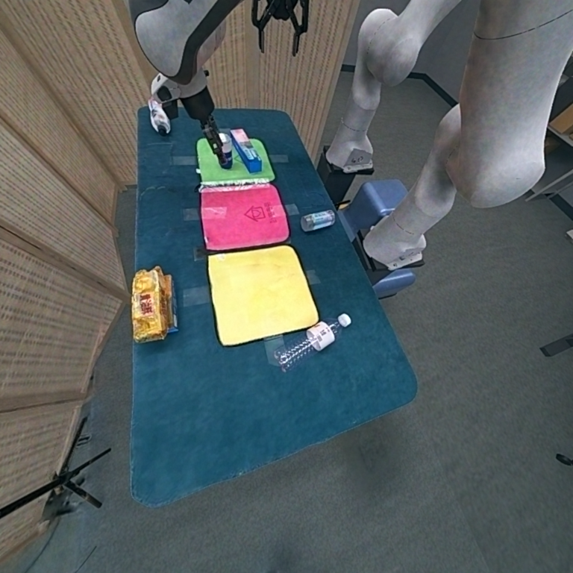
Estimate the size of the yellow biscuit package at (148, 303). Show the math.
Real size: about 17.0 cm
Endpoints: (148, 271), (150, 340)
Apparent size = sqrt((150 - 148)^2 + (340 - 271)^2) = 69 px
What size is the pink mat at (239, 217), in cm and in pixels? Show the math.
Real size: about 34.8 cm
Endpoints: (200, 222), (297, 210)
Apparent size = sqrt((297 - 200)^2 + (222 - 210)^2) = 98 px
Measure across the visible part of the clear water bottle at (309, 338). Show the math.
Real size: about 5.8 cm
Endpoints: (305, 331), (317, 352)
Apparent size = sqrt((317 - 305)^2 + (352 - 331)^2) = 24 px
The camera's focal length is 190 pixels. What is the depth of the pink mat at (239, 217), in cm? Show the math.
Depth = focal length * real size / apparent size = 190 * 34.8 / 98 = 67.5 cm
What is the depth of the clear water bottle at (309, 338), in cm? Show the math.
Depth = focal length * real size / apparent size = 190 * 5.8 / 24 = 45.9 cm
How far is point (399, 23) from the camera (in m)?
0.498
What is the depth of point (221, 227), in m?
0.630
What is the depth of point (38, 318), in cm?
70.8
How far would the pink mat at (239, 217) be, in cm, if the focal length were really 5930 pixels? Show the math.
Depth = focal length * real size / apparent size = 5930 * 34.8 / 98 = 2105.8 cm
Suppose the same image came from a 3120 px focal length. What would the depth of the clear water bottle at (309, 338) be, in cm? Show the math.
Depth = focal length * real size / apparent size = 3120 * 5.8 / 24 = 754.0 cm
